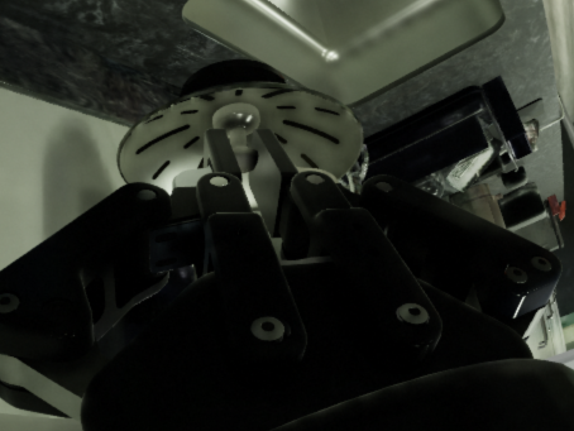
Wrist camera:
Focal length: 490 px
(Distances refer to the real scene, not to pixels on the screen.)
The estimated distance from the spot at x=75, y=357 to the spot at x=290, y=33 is ninety-three centimetres.
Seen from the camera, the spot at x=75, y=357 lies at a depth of eight centimetres.
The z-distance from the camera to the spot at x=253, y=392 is seven centimetres.
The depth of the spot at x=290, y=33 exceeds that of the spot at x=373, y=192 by seventy-nine centimetres.
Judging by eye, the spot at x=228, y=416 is seven centimetres from the camera.
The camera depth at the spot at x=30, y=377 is eight centimetres.
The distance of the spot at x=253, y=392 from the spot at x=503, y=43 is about one hundred two centimetres.
